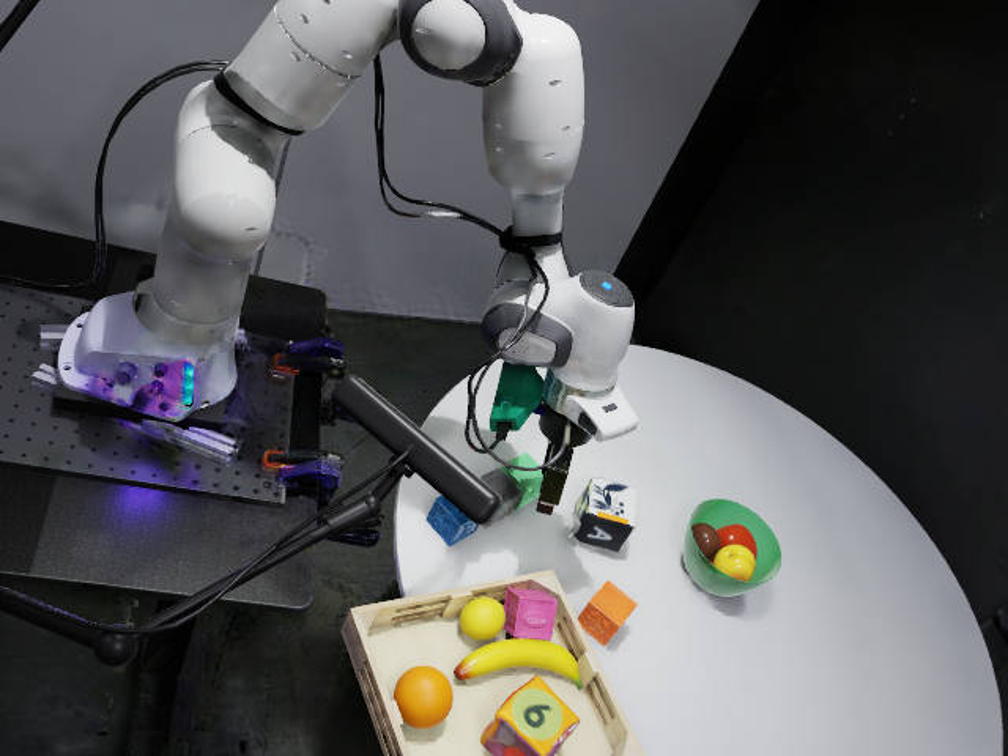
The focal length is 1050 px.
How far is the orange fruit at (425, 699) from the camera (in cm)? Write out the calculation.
Real span ≈ 7.1 cm
Endpoints: (412, 668), (436, 724)
Span in the image = √((436 − 412)² + (724 − 668)²) = 61 px
Depth = focal length × real span ÷ span in the image = 1050 × 7.1 ÷ 61 = 122.2 cm
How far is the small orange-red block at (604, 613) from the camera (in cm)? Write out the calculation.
Real span ≈ 7.3 cm
Endpoints: (589, 633), (622, 592)
Span in the image = √((622 − 589)² + (633 − 592)²) = 53 px
Depth = focal length × real span ÷ span in the image = 1050 × 7.3 ÷ 53 = 144.6 cm
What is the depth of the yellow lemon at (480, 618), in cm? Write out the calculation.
Real span ≈ 5.9 cm
Endpoints: (459, 618), (505, 618)
Span in the image = 505 − 459 = 46 px
Depth = focal length × real span ÷ span in the image = 1050 × 5.9 ÷ 46 = 134.7 cm
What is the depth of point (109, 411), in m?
1.326
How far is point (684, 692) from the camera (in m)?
1.447
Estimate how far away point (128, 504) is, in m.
1.287
